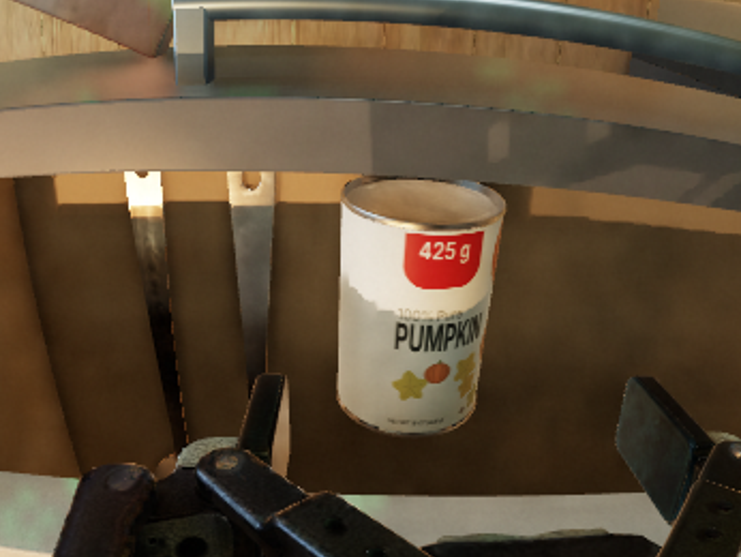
Operator: fingertips—the pumpkin can @ x=433, y=335 distance?
Robot: 113 mm.
Operator: For the next grasp on the steel utensil @ x=153, y=241, shift left or shift right?
Robot: Left.
Operator: The steel utensil @ x=153, y=241: still ahead of the fingertips after they advance 100 mm in the direction they face? True or false?
Robot: True.
Operator: Along the gripper's pointing direction, how far is the fingertip plane from the spot at x=446, y=196?
Robot: 148 mm.
Operator: If the jaws kept going straight ahead, would they pass within 20 mm of the spot at x=446, y=196? True or false?
Robot: False.
Operator: What's the left-right separation from the fingertips to the metal utensil @ x=249, y=262?
Robot: Left 80 mm.
